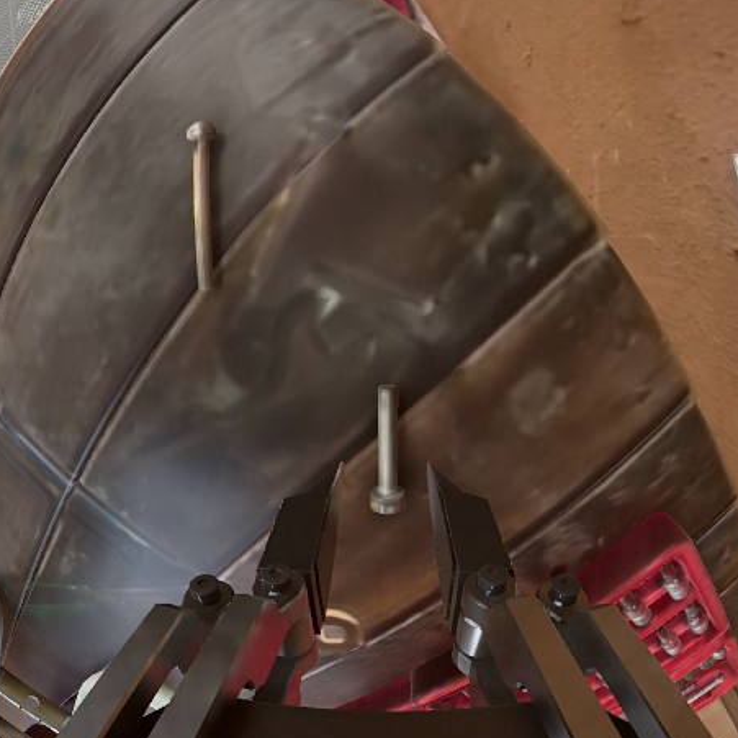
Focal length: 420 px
range to the spot at pixel (349, 460) (cm) = 14
pre-approach end effector alignment for the spot at pixel (319, 108) (cm; use signs: + is right and up) = [-2, +11]
fingertip-to-spot at pixel (40, 459) lateral offset (cm; count right as positive) = -16
